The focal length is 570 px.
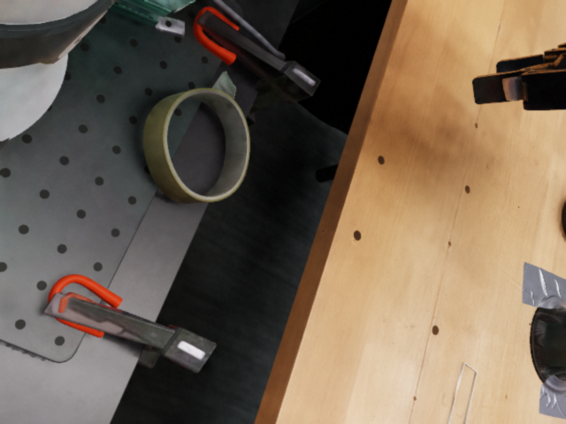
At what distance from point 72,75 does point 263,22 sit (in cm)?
18.5

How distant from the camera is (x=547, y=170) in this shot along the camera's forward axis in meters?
0.714

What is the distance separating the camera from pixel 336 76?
144.7cm

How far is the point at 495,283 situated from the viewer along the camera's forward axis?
0.618m

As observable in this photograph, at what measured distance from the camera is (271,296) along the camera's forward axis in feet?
4.856

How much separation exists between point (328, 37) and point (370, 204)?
888mm

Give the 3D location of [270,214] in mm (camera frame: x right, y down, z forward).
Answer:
(-34, 6, 1511)

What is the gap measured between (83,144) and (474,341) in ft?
1.409

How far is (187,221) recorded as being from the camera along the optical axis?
16.67 inches

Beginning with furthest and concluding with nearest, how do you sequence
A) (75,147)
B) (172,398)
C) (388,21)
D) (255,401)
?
1. (255,401)
2. (172,398)
3. (388,21)
4. (75,147)

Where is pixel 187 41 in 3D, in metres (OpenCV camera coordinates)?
(-0.073, -0.129, 0.428)

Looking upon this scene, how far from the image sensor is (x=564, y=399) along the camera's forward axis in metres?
0.671

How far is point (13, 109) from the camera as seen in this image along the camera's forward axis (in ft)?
0.944

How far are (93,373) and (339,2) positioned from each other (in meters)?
1.029

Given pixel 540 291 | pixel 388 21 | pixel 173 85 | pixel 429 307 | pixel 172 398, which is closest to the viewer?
pixel 173 85

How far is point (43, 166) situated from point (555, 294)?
59.9 centimetres

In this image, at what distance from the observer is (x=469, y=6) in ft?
2.148

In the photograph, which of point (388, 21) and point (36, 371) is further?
point (388, 21)

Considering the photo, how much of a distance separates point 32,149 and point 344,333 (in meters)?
0.283

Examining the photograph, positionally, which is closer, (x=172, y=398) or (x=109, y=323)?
(x=109, y=323)

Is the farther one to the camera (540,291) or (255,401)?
(255,401)

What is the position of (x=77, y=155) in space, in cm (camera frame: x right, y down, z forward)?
(-13.4, -3.7, 36.8)

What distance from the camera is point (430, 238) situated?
56.3 cm
